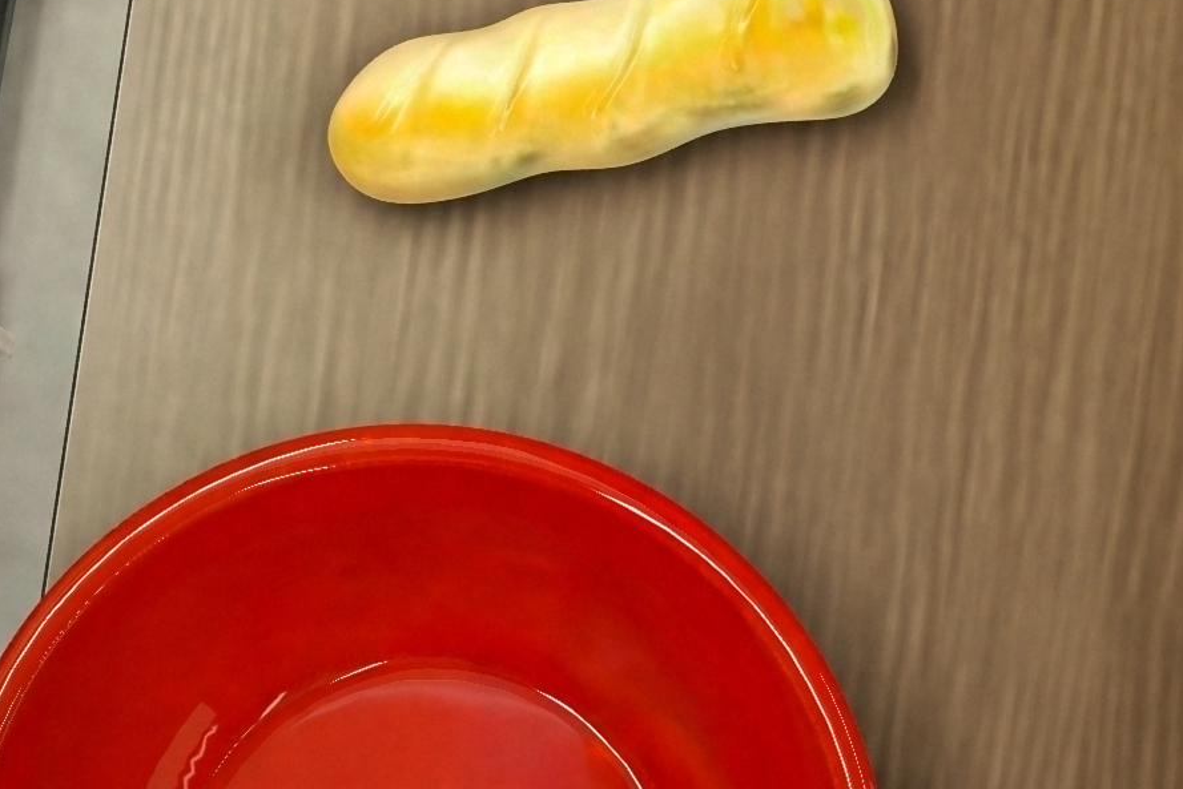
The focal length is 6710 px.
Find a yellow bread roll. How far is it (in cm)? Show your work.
Location: (465, 93)
Opposite edges: (328, 135), (891, 8)
Size in pixels = √((891 − 328)² + (135 − 8)²) = 577 px
Real size ≈ 10.0 cm
Distance = focal length × real size ÷ size in pixels = 6710 × 10.0 ÷ 577 = 116.3 cm
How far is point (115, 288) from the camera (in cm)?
118.8
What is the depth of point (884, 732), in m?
1.168
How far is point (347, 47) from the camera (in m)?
1.192
